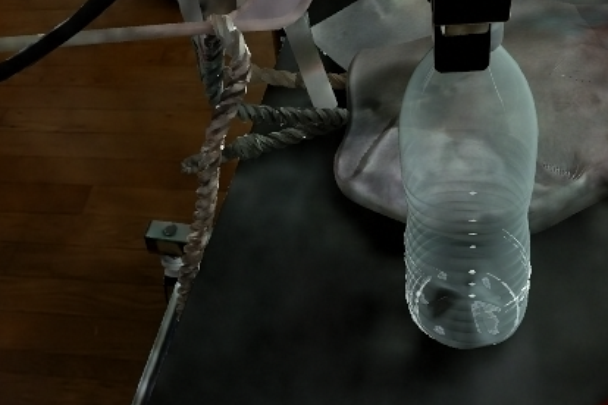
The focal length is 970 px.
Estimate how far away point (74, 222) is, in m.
1.268
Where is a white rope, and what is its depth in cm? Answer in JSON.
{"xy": [226, 100], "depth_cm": 50.8}
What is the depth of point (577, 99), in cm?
58.9
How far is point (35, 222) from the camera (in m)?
1.280
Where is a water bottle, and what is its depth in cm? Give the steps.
Location: (463, 303)
Edges: (405, 200), (531, 194)
Size in pixels = sqrt((531 - 405)^2 + (200 - 194)^2) = 126 px
Actual size ≈ 5.8 cm
Depth = focal length * actual size / size in pixels = 970 * 5.8 / 126 = 44.7 cm
